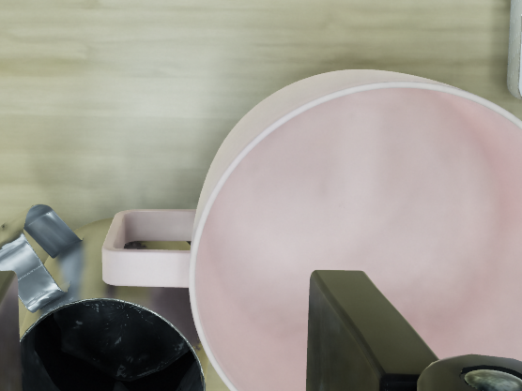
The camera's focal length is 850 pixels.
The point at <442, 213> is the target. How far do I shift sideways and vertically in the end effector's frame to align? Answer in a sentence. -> You'd move 4.5 inches right and 1.2 inches down.
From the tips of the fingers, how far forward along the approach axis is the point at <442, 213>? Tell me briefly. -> Approximately 9.1 inches.
